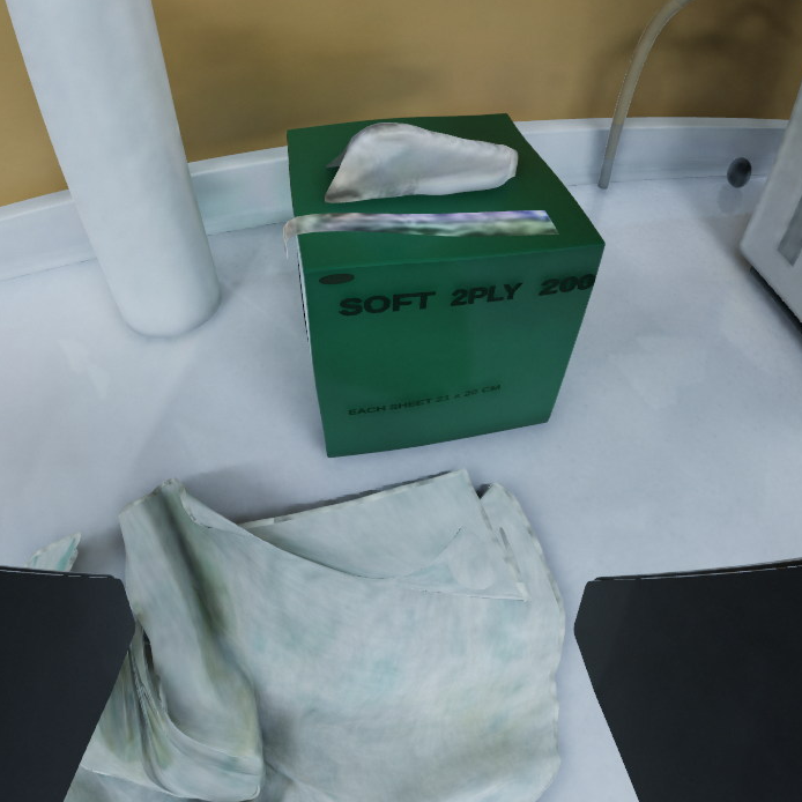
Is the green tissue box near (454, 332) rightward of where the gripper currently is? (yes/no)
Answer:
Yes
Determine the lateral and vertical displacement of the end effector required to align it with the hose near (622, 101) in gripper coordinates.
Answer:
Right 0.183 metres, up 0.098 metres
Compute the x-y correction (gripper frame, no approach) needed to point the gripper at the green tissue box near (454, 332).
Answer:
Right 0.038 metres, down 0.011 metres
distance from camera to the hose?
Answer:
0.378 metres
